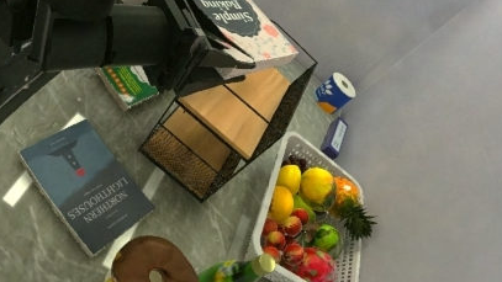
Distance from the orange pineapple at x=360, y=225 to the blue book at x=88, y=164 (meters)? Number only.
0.535
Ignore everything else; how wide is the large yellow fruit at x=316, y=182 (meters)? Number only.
0.081
